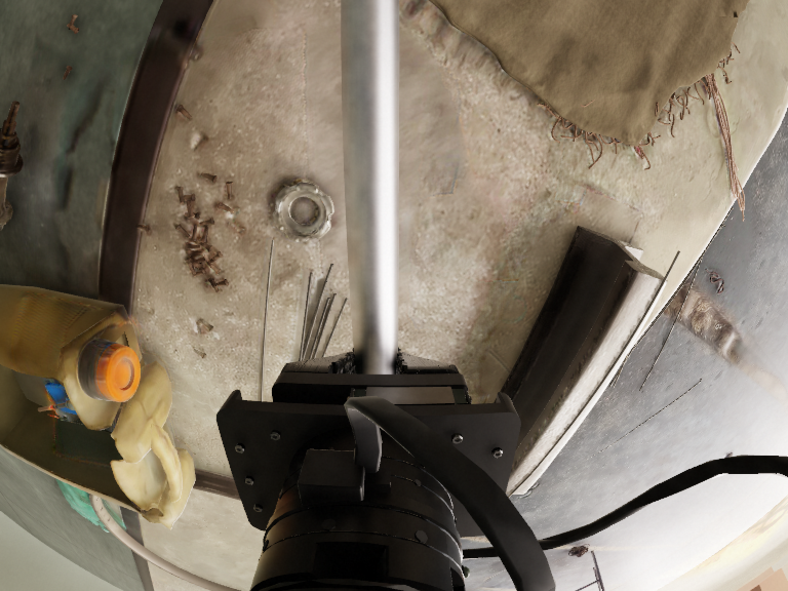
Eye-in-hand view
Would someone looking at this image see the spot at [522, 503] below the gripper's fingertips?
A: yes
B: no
A
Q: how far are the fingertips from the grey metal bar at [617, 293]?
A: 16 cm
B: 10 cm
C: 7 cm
A
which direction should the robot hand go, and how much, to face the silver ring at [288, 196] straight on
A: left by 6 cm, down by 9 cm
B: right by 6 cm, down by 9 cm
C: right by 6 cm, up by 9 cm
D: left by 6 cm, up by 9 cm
D
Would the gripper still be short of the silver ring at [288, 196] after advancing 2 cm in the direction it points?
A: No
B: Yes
B
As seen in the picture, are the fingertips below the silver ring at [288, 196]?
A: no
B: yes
B
